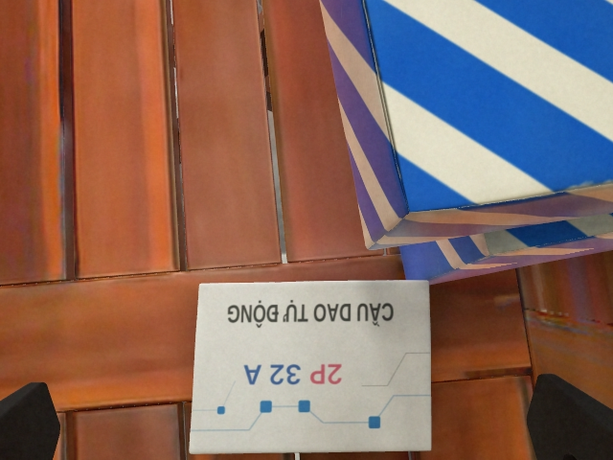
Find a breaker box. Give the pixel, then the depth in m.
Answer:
[307, 388], 0.164 m

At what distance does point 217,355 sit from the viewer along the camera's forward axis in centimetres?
16.7

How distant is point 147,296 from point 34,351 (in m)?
0.05

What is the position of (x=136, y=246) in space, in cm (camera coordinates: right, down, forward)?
(-6.8, 0.7, 21.0)

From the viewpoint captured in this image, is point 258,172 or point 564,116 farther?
point 258,172

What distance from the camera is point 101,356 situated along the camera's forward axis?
0.20m

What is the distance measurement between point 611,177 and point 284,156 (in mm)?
153

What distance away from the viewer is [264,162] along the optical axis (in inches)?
8.50

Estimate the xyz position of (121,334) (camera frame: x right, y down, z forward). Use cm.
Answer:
(-7.2, 4.1, 20.3)

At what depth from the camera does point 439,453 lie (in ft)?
0.64

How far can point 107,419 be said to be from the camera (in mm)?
198

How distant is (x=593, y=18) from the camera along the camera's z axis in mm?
78

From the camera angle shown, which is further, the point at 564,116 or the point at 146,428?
the point at 146,428

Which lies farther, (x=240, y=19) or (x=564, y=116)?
(x=240, y=19)

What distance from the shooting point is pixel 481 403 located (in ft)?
0.65

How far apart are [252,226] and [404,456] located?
10.5 cm

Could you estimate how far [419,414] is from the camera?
16.3cm
